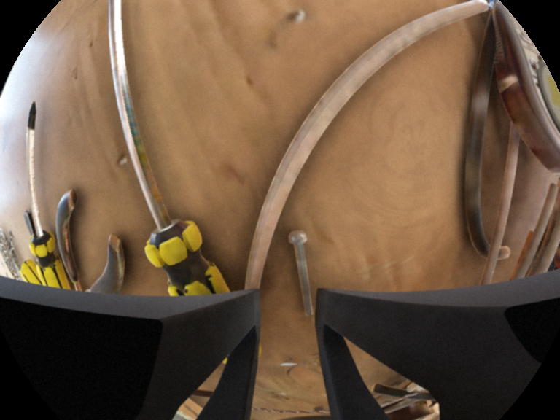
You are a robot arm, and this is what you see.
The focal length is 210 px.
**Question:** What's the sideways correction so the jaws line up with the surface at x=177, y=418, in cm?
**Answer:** left by 11.1 centimeters

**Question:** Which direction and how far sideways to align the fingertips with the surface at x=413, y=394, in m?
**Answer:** right by 0.086 meters

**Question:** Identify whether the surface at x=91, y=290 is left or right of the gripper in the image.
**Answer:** left

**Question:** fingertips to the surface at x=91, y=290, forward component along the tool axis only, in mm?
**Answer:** roughly 10 millimeters

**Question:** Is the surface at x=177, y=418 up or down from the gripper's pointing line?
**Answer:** down

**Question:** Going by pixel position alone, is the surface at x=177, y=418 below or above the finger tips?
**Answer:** below

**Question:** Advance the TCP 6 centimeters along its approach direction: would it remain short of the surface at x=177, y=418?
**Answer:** nope

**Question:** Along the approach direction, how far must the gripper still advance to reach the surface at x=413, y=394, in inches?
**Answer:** roughly 0.3 inches

